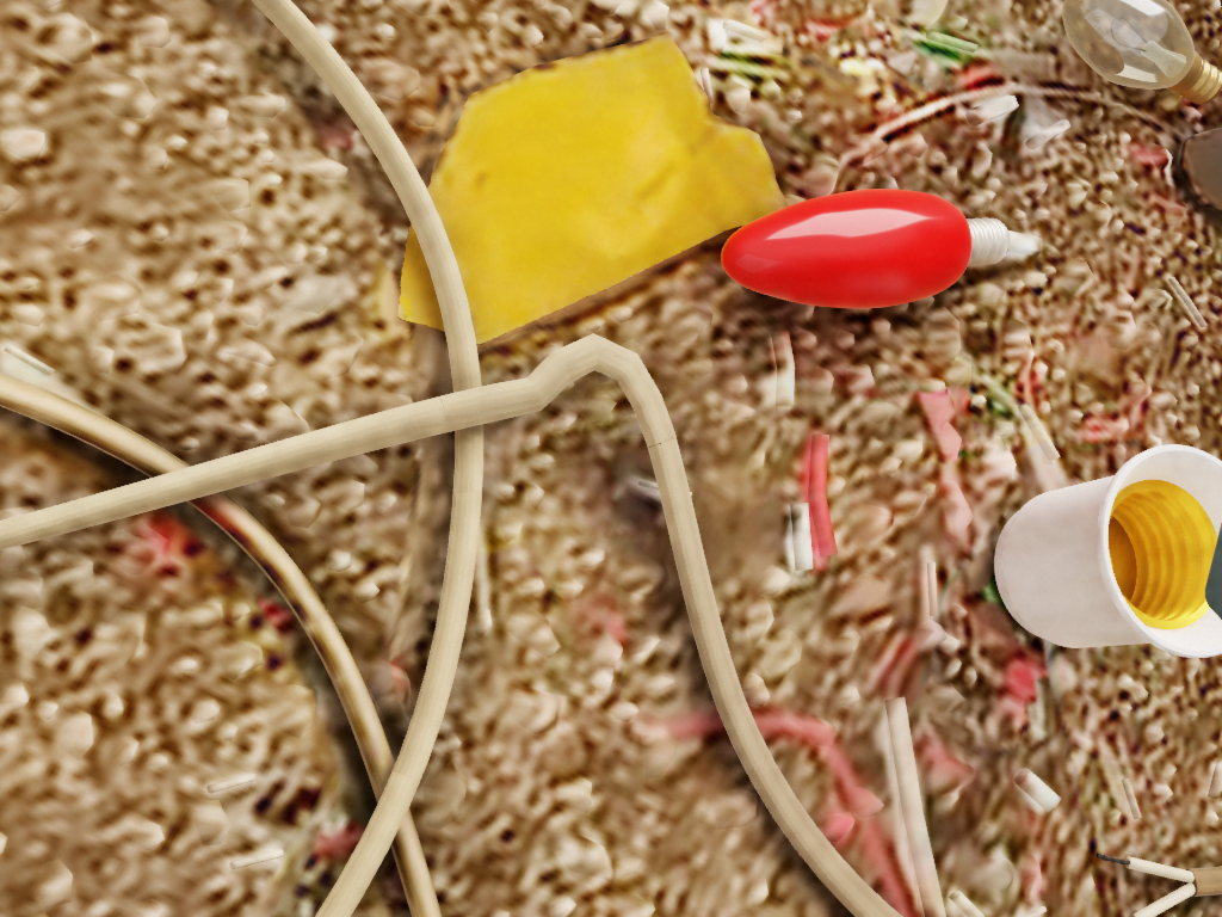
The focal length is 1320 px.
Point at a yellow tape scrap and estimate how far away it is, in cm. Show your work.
Pixel: (585, 158)
Edge pixels: (540, 64), (634, 275)
Size in pixels = √((634 - 540)² + (275 - 64)²) = 231 px
Actual size ≈ 4.6 cm
Depth = focal length × actual size / size in pixels = 1320 × 4.6 / 231 = 26.3 cm
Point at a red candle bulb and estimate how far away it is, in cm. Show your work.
Pixel: (832, 239)
Edge pixels: (861, 189), (868, 307)
Size in pixels = √((868 - 861)² + (307 - 189)²) = 118 px
Actual size ≈ 2.3 cm
Depth = focal length × actual size / size in pixels = 1320 × 2.3 / 118 = 25.7 cm
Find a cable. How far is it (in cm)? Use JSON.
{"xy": [451, 296], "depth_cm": 24.3}
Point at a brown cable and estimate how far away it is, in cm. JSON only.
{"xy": [323, 642], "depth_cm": 22.6}
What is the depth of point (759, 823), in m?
0.253
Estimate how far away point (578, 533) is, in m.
0.251
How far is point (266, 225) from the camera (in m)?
0.241
